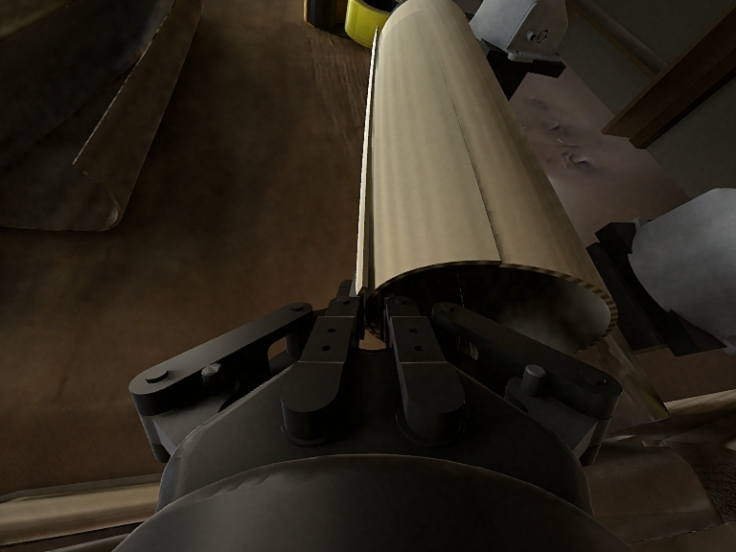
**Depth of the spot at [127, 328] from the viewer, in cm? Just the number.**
20.0

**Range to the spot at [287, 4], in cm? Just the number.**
50.1

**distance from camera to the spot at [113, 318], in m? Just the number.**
0.201

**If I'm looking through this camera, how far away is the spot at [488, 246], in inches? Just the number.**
4.0

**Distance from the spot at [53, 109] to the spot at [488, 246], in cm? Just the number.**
35.1

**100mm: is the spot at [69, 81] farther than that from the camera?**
yes

